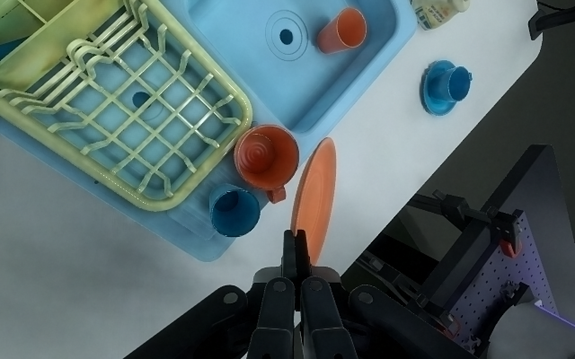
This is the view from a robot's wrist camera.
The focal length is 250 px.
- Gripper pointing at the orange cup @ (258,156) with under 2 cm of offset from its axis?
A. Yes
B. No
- B.
